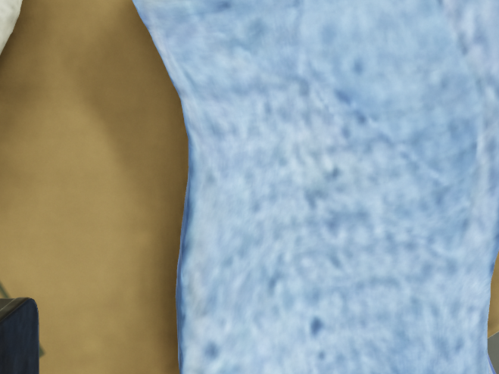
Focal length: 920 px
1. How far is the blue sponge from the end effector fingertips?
1.3 inches
